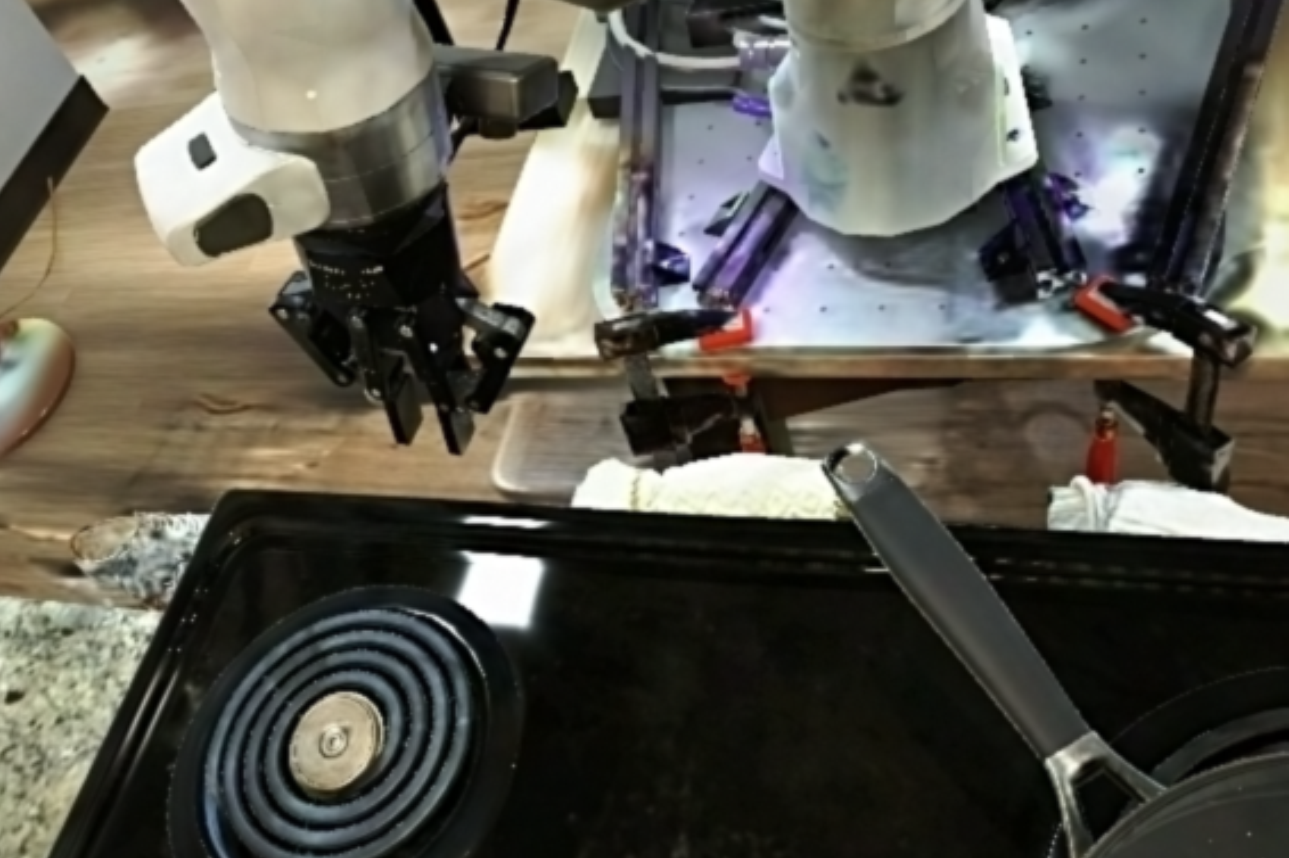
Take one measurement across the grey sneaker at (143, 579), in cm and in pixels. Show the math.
True size ~ 9.2 cm
Endpoints: (134, 598), (159, 548)
Size in the image = sqrt((159 - 134)**2 + (598 - 548)**2) = 56 px
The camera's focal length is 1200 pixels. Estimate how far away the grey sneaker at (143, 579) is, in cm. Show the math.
Depth = focal length * true size / size in the image = 1200 * 9.2 / 56 = 197.1 cm
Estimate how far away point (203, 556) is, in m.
0.71
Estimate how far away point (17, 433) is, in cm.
229.6
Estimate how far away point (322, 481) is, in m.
2.01
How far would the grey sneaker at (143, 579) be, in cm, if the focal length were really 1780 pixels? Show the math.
Depth = focal length * true size / size in the image = 1780 * 9.2 / 56 = 292.4 cm
